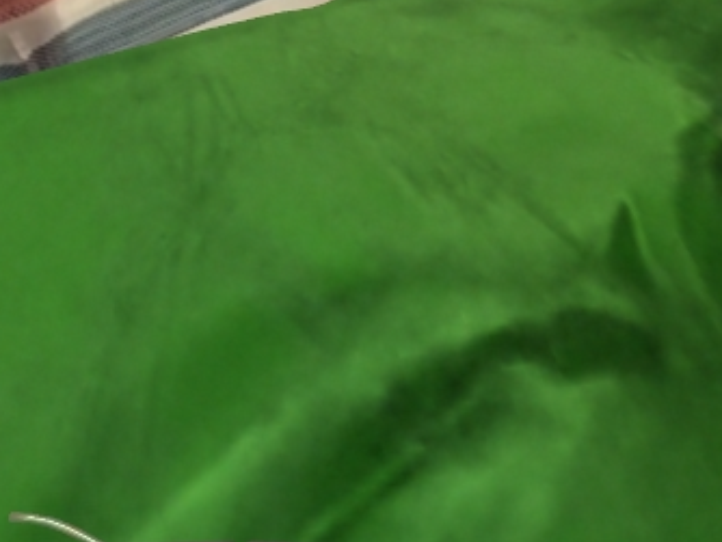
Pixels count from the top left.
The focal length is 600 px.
The range from the camera to the point at (236, 478) is 12.9 centimeters.
The 3D distance between the point at (236, 478) and the point at (137, 145) comes to 10.6 centimeters.
Along the camera's viewing axis, the point at (385, 353) is 15.2 centimeters out.
From the lens, the point at (208, 238) is about 16.3 centimeters away.
Out of the point at (701, 130) and the point at (651, 463), the one further from the camera is the point at (701, 130).
The range from the camera to the point at (126, 80) is 19.4 centimeters.
